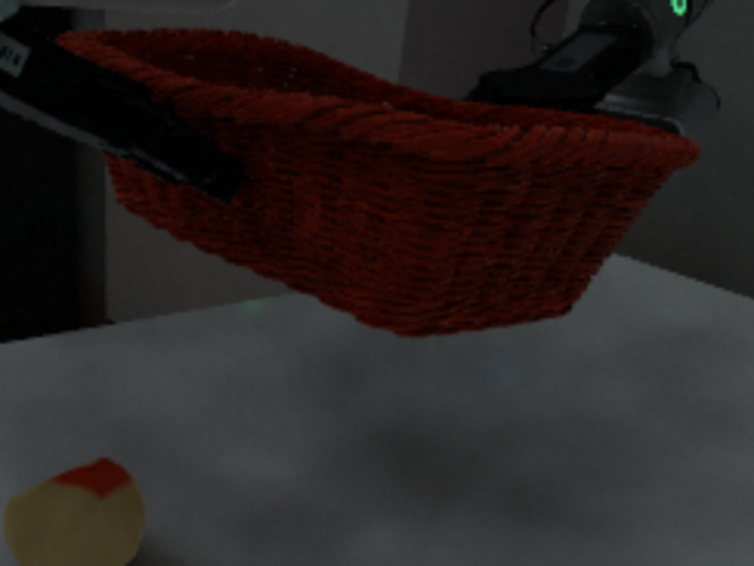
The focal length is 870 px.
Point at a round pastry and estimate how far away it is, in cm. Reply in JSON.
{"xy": [69, 542], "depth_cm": 35.5}
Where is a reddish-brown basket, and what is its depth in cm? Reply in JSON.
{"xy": [397, 168], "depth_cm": 31.2}
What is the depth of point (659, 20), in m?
0.551
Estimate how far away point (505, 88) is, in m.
0.536
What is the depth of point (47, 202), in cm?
74.3
